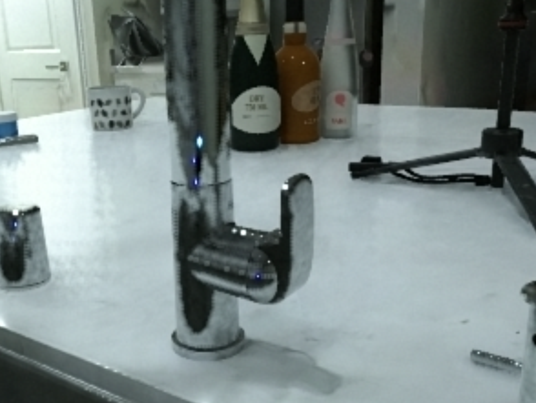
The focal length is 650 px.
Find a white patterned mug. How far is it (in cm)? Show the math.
Location: (117, 103)
Endpoints: (115, 86), (115, 130)
Span in pixels = 130 - 86 = 44 px
True span ≈ 9.3 cm
Depth = focal length · true span / span in pixels = 650 · 9.3 / 44 = 137.4 cm
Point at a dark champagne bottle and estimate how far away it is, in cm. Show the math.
Location: (252, 97)
Endpoints: (231, 49), (274, 49)
Span in pixels = 274 - 231 = 43 px
True span ≈ 6.9 cm
Depth = focal length · true span / span in pixels = 650 · 6.9 / 43 = 104.3 cm
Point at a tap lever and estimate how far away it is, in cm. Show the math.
Location: (285, 247)
Endpoints: (268, 304), (308, 175)
Span in pixels = √((308 - 268)² + (304 - 175)²) = 135 px
True span ≈ 7.8 cm
Depth = focal length · true span / span in pixels = 650 · 7.8 / 135 = 37.6 cm
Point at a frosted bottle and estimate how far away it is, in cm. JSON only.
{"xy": [341, 84], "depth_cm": 112.0}
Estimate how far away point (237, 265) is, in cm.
37.6
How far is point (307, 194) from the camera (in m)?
0.358
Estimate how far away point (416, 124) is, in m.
1.276
